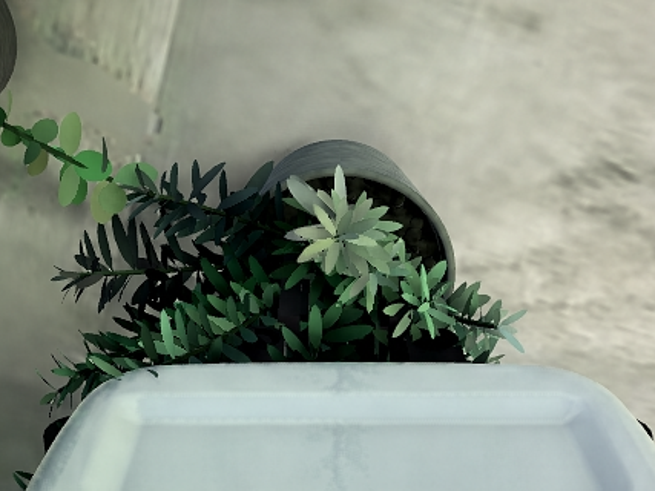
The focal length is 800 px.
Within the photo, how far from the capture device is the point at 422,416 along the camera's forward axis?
0.13 m

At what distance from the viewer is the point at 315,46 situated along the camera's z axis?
270mm

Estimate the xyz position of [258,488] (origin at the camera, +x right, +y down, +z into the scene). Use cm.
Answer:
(-1.0, 3.6, 11.9)

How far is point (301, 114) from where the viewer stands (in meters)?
0.28

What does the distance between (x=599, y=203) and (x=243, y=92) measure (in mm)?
134

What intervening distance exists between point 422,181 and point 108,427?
0.18 meters

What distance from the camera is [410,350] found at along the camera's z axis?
0.17 metres

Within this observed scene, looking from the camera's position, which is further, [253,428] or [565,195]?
[565,195]

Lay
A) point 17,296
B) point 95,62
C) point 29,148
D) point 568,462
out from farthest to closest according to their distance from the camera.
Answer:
point 17,296, point 95,62, point 29,148, point 568,462

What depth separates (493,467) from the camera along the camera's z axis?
12.3cm

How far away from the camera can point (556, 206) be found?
11.54 inches

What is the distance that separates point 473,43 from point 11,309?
0.20 m

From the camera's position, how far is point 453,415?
134 millimetres

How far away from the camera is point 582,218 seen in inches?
11.62

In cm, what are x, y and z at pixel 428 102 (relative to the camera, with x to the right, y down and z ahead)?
(3.5, -4.9, 27.7)

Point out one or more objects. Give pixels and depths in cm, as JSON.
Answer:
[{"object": "green spiky potted plant", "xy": [309, 195], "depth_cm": 17.5}]

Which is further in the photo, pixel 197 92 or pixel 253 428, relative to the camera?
pixel 197 92

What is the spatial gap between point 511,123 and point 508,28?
0.03m
